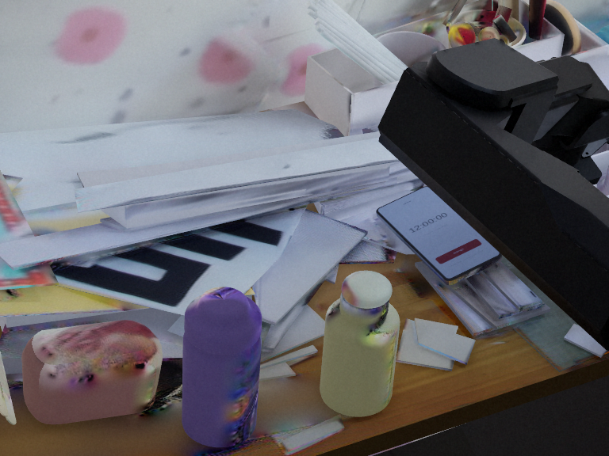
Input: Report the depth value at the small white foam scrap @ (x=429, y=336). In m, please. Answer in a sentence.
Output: The small white foam scrap @ (x=429, y=336) sits about 2.09 m away.
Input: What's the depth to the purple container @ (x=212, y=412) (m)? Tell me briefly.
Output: About 1.91 m from the camera.
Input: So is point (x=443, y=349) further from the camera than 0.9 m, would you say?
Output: Yes
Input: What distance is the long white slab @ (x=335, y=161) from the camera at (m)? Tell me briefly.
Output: Around 2.22 m.
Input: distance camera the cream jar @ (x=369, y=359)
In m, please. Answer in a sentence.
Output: It's roughly 1.94 m from the lens.
